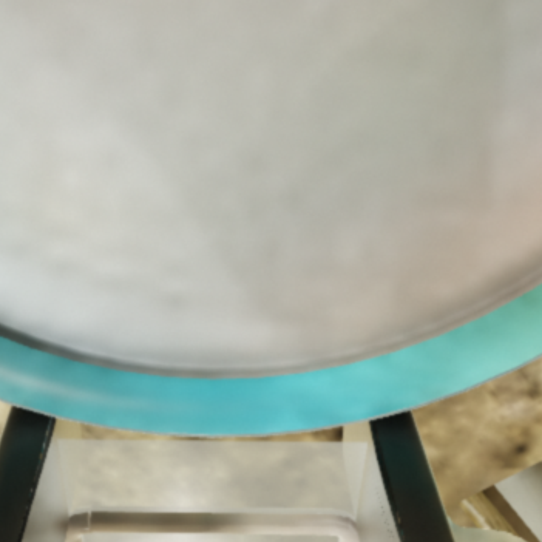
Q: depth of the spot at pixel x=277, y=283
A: 8.3 cm
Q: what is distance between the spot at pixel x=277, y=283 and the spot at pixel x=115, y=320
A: 2.3 cm
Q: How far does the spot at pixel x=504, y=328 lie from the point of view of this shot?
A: 8.5 cm
